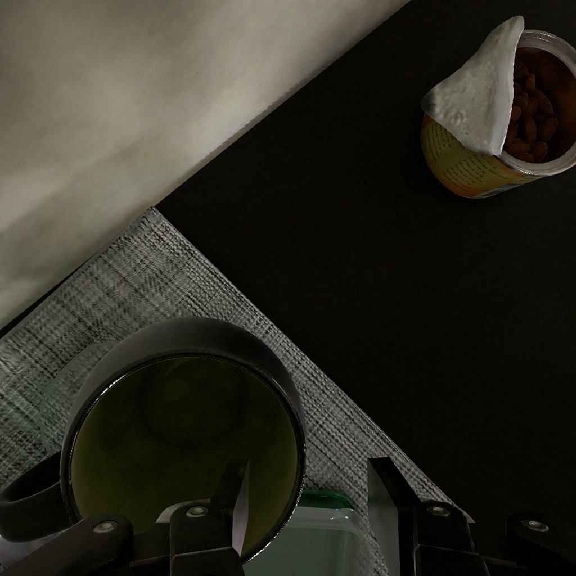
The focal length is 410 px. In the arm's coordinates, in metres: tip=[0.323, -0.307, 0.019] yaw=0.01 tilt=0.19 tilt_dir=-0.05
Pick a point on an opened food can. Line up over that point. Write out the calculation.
Opened food can: pixel (450, 113)
Spot straight below the gripper: (266, 405)
Gap right in the image ≈ 0.103 m
Gap up in the image ≈ 0.170 m
Image right, in the arm's axes = (cos(yaw), sin(yaw)) = (cos(0.01), sin(0.01)) = (1.000, 0.010)
Image up, in the arm's axes = (-sin(yaw), cos(yaw)) = (-0.010, 1.000)
Move = gap right × image right + gap up × image up = 0.103 × (1.000, 0.010) + 0.170 × (-0.010, 1.000) = (0.101, 0.171) m
Target = tip + move = (0.323, -0.307) + (0.101, 0.171) = (0.424, -0.136) m
Length of the move = √(0.101² + 0.171²) = 0.199 m
Lined up before moving (within 0.02 m)? 0.199 ≥ 0.02, so no
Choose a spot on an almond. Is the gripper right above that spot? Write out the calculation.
Almond: pixel (548, 125)
Spot straight below the gripper: (266, 405)
Gap right in the image ≈ 0.183 m
Gap up in the image ≈ 0.176 m
Image right, in the arm's axes = (cos(yaw), sin(yaw)) = (cos(0.01), sin(0.01)) = (1.000, 0.010)
Image up, in the arm's axes = (-sin(yaw), cos(yaw)) = (-0.010, 1.000)
Move = gap right × image right + gap up × image up = 0.183 × (1.000, 0.010) + 0.176 × (-0.010, 1.000) = (0.181, 0.178) m
Target = tip + move = (0.323, -0.307) + (0.181, 0.178) = (0.504, -0.129) m
Length of the move = √(0.181² + 0.178²) = 0.254 m
Lined up (within 0.02 m)? 0.254 ≥ 0.02, so no
